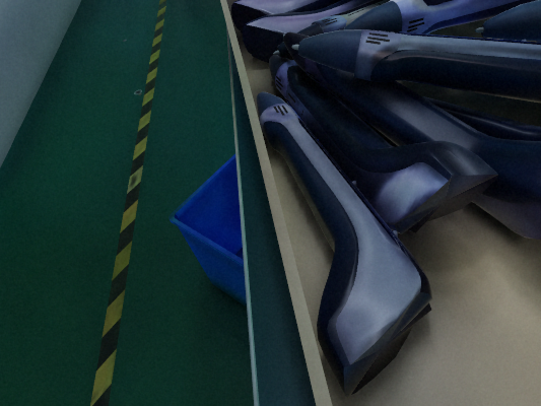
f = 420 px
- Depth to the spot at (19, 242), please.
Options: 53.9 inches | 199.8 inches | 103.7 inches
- 53.9 inches
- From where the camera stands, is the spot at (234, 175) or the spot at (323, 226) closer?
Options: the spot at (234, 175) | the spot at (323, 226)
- the spot at (323, 226)
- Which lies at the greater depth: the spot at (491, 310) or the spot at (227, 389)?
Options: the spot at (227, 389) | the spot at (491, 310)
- the spot at (227, 389)
